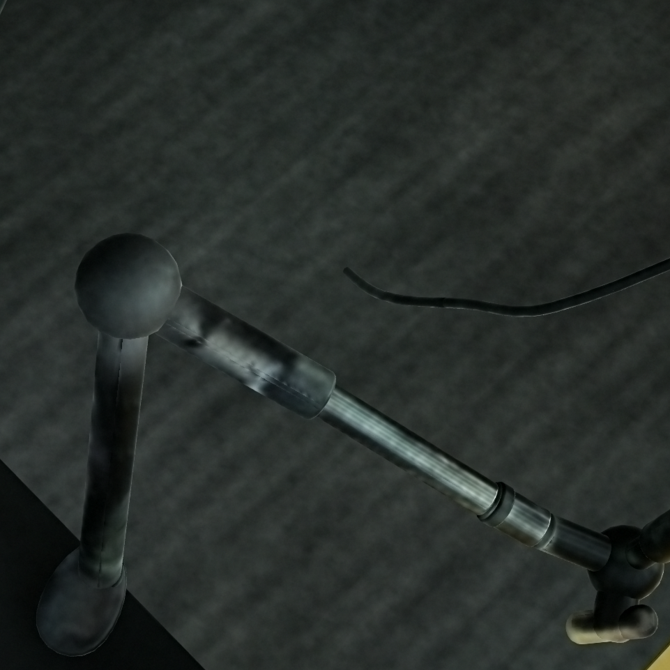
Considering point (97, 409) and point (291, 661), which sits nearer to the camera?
point (97, 409)

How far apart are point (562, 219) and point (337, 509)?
340 mm

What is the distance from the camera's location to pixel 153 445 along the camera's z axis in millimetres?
2149

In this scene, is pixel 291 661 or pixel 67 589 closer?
pixel 67 589

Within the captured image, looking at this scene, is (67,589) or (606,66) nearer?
(67,589)

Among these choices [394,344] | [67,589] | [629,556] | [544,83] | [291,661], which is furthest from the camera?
[544,83]

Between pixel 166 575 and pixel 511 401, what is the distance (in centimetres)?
32.2

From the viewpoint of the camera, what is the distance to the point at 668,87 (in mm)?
2370

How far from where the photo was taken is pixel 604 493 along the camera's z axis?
7.119ft

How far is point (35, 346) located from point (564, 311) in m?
0.438

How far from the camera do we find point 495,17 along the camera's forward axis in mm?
2388

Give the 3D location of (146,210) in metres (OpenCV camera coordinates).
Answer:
(-0.157, -0.103, 2.254)

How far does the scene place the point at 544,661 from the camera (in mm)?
2094

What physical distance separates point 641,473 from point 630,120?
13.41 inches

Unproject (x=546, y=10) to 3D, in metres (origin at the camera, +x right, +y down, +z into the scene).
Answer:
(0.187, -0.288, 2.397)

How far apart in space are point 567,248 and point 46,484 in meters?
0.489

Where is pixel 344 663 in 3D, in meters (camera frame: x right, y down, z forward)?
(0.007, 0.252, 2.076)

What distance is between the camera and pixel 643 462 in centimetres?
218.7

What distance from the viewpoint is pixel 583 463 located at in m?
2.181

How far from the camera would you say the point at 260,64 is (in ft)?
7.668

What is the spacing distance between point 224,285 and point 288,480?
0.184 meters

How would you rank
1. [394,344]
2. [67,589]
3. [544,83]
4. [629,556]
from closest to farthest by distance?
[629,556] → [67,589] → [394,344] → [544,83]

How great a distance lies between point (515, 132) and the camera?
2331 millimetres
